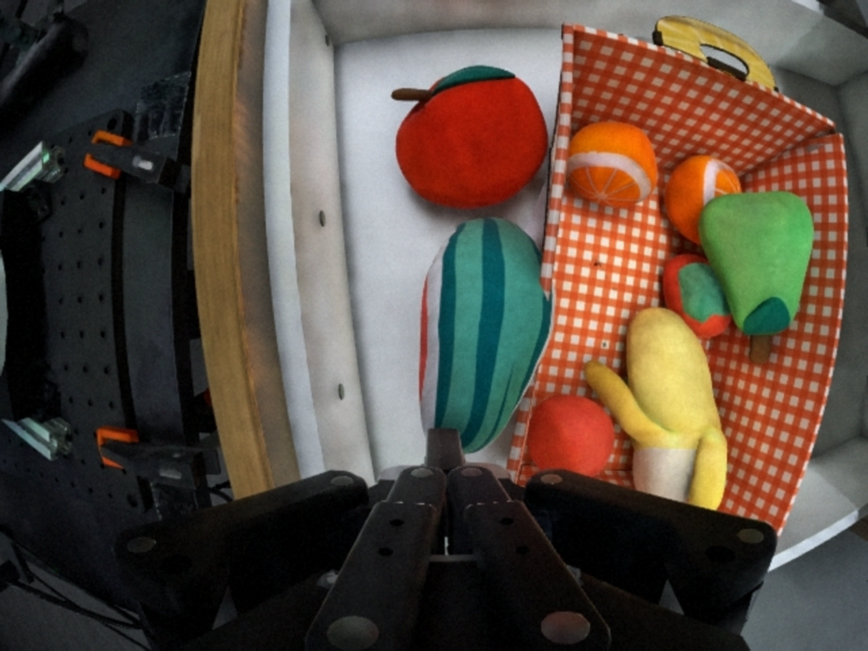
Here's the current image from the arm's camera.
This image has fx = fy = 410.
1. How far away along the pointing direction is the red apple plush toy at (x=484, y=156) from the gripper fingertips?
0.052 meters
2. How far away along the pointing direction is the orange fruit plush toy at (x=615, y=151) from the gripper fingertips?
0.055 meters
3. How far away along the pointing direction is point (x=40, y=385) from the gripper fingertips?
0.080 meters
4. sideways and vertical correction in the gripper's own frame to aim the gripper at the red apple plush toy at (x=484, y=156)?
right 0.021 meters, up 0.122 meters
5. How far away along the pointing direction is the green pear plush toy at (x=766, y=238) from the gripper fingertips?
0.019 meters
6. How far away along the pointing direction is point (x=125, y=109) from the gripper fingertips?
0.097 meters
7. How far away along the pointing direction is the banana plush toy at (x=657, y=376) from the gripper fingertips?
0.070 meters
